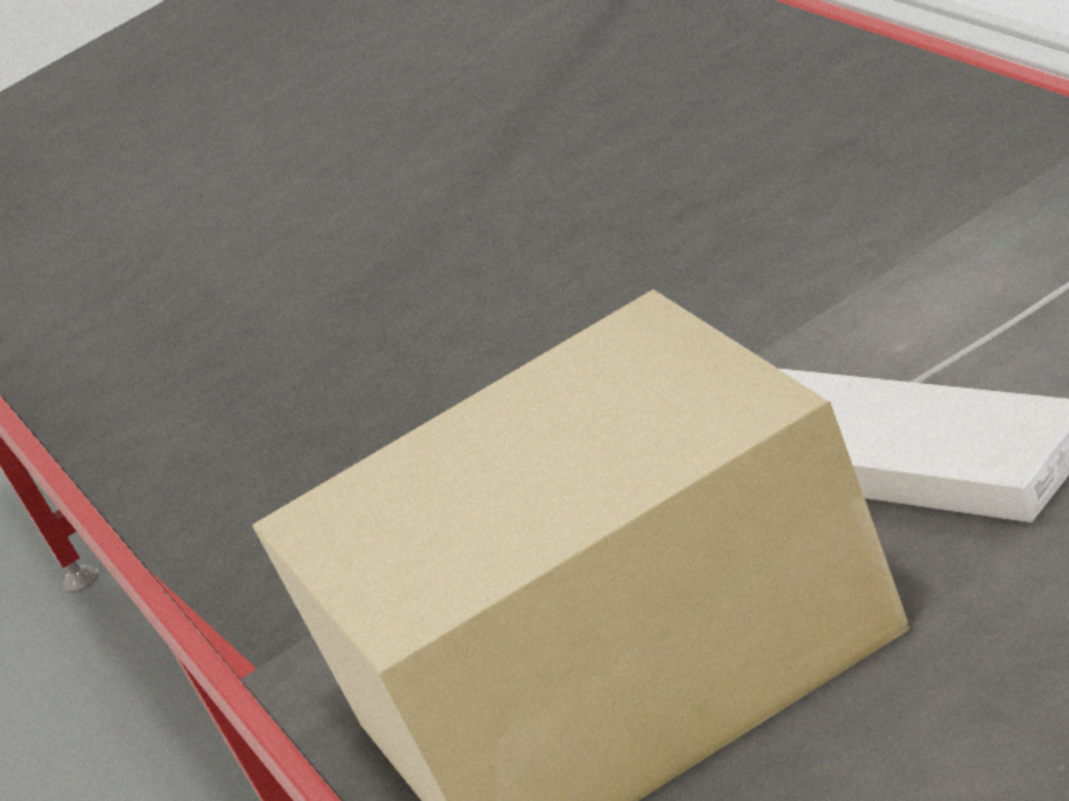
Prompt: Across, is the brown cardboard box near (542,686) bigger than 3 feet? Yes or no?
Response: no

